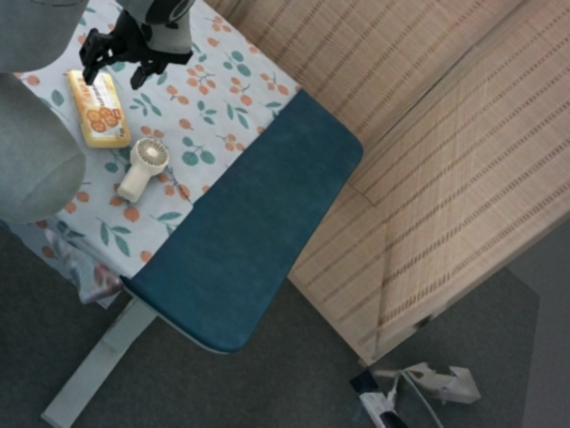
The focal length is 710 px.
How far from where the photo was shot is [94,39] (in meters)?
1.053

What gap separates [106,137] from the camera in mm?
1192

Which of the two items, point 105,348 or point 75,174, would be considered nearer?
point 75,174

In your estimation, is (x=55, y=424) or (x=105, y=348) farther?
(x=105, y=348)

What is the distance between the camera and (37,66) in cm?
59.5

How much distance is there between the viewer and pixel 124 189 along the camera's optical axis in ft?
3.785

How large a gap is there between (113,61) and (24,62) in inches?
20.94

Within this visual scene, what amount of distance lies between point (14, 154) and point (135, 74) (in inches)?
22.54

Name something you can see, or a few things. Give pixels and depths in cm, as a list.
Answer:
- white handheld fan [151,158]: 120.5 cm
- yellow biscuit package [109,115]: 121.9 cm

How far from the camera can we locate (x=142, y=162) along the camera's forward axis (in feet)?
3.911

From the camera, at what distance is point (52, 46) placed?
0.583 meters

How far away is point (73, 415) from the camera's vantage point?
167.2 centimetres

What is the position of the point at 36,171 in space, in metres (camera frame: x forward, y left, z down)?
(0.640, 0.223, -0.038)

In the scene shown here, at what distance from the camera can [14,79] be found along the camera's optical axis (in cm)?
67.2

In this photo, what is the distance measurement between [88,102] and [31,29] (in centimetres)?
67.4

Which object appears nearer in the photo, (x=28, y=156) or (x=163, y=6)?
(x=28, y=156)

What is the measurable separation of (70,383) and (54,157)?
1195mm

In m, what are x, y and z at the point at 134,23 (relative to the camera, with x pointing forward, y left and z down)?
(1.035, 0.219, -0.277)
